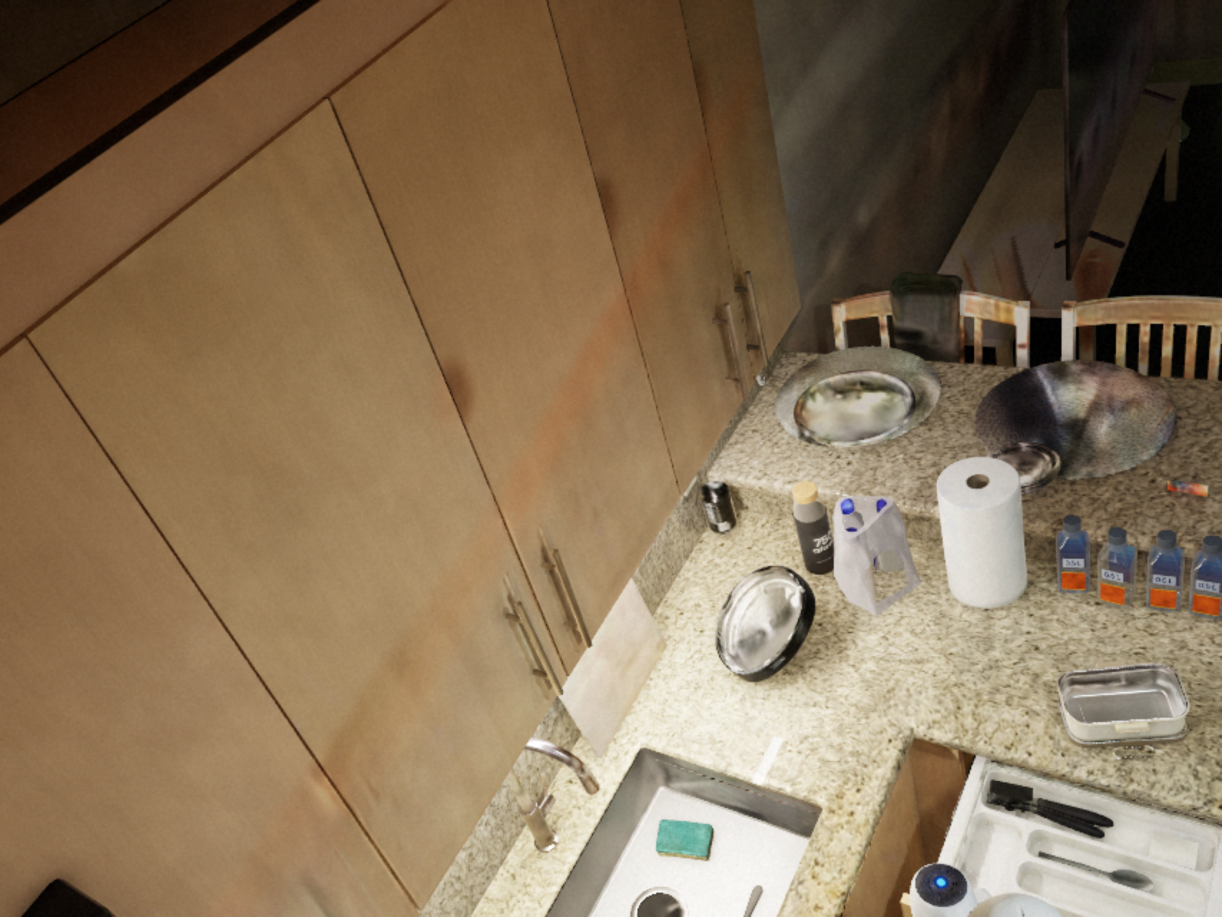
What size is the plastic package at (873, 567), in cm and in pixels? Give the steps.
Physical span ≈ 24.2 cm
Edge pixels: (854, 495), (885, 608)
Apparent span = √((885 − 854)² + (608 − 495)²) = 117 px
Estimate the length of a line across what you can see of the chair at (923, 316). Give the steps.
Physical span ≈ 46.2 cm
Edge pixels: (831, 310), (1029, 323)
Apparent span = √((1029 − 831)² + (323 − 310)²) = 198 px
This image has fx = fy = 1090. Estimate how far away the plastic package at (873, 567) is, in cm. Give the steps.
Distance = focal length × physical span / apparent span = 1090 × 24.2 / 117 = 225.5 cm
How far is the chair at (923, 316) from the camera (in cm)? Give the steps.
Distance = focal length × physical span / apparent span = 1090 × 46.2 / 198 = 254.3 cm
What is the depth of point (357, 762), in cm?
128.0
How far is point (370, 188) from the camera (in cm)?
115.7
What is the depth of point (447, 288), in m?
1.28
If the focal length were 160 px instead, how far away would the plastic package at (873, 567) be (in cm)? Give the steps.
Distance = focal length × physical span / apparent span = 160 × 24.2 / 117 = 33.1 cm
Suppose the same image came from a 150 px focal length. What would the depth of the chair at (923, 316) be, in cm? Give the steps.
Distance = focal length × physical span / apparent span = 150 × 46.2 / 198 = 35.0 cm
